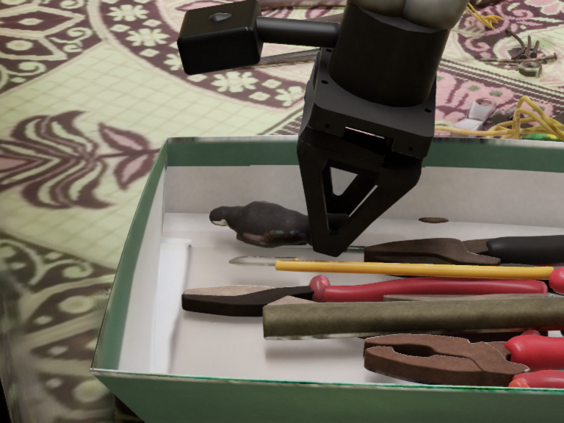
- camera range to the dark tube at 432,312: 1095 mm.
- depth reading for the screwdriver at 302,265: 1154 mm.
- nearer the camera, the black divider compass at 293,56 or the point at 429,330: The point at 429,330.
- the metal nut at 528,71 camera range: 1415 mm.
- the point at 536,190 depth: 1228 mm.
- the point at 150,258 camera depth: 1164 mm.
